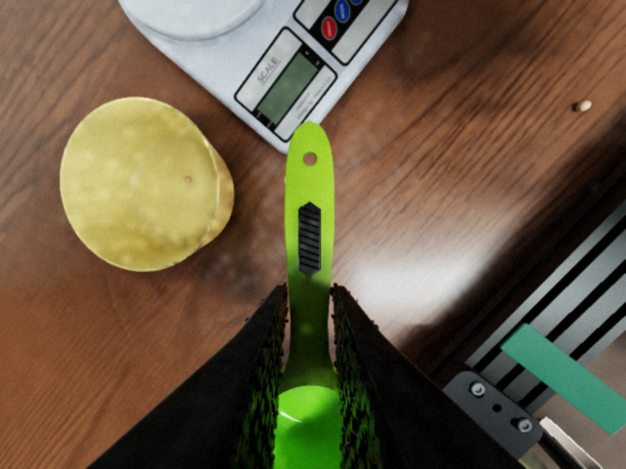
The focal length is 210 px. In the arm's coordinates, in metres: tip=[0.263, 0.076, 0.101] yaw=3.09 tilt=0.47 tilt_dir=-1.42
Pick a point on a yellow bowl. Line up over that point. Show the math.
Yellow bowl: at (156, 152)
Where the gripper would land: (320, 253)
Offset right in the picture ≈ -0.150 m
Offset up in the picture ≈ 0.087 m
Picture right, in the arm's axes = (cos(yaw), sin(yaw)) = (cos(3.09), sin(3.09)) = (-0.999, 0.052)
Picture up, in the arm's axes = (-sin(yaw), cos(yaw)) = (-0.052, -0.999)
Move = offset right * picture right + offset up * picture up = -0.150 * (-0.999, 0.052) + 0.087 * (-0.052, -0.999) = (0.145, -0.095) m
New position = tip + move = (0.263, 0.076) + (0.145, -0.095) = (0.408, -0.019) m
Distance to move = sqrt(0.145^2 + (-0.095)^2) = 0.173 m
Already lined up (within 0.02 m)? 0.173 >= 0.02, so no
